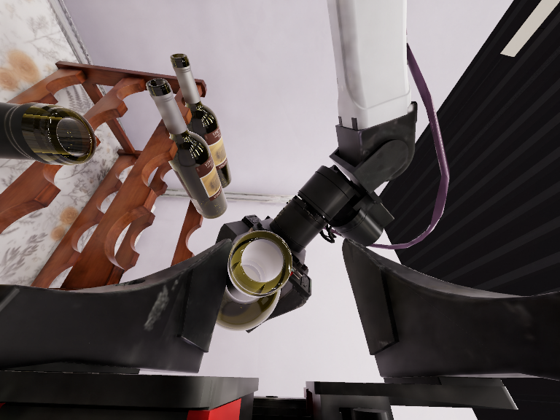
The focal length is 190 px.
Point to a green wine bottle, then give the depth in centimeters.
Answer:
[267, 262], 11.3 centimeters

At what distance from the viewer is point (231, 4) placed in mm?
418

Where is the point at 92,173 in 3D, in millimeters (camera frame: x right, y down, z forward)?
(-448, -88, 454)

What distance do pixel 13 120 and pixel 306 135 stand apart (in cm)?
63.8

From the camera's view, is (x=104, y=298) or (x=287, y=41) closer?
(x=104, y=298)

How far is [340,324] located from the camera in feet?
1.84

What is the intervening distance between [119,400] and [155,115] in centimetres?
73.1

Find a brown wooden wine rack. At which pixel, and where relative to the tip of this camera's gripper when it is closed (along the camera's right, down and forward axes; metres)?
(83, 274), offset (-0.183, 0.039, 0.031)

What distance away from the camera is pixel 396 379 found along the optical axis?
8.6 centimetres

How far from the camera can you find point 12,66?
299 millimetres

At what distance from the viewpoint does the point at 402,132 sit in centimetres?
19.0

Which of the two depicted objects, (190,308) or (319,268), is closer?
(190,308)

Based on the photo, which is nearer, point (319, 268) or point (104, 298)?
point (104, 298)

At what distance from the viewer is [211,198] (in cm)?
41.4

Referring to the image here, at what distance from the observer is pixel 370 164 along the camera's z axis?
196 millimetres

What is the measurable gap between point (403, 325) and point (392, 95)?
188mm

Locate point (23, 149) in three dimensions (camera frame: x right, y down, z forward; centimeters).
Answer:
(-12.2, -2.9, 9.1)

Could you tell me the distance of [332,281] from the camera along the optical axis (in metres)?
0.65

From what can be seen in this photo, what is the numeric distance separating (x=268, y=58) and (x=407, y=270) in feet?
1.93
